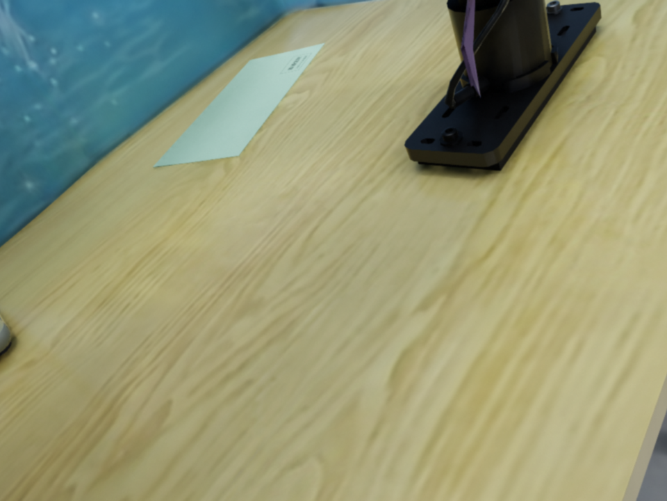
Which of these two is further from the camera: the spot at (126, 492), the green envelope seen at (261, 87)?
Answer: The green envelope seen at (261, 87).
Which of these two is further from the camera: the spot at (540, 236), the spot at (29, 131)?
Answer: The spot at (29, 131).
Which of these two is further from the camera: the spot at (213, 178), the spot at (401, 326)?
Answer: The spot at (213, 178).
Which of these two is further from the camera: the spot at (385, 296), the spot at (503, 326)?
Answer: The spot at (385, 296).
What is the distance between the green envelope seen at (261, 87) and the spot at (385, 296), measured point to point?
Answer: 38.4 cm.
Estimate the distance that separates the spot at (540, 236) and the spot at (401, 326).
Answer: 9.0 cm.
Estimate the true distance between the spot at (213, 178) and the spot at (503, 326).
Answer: 31.7 cm.
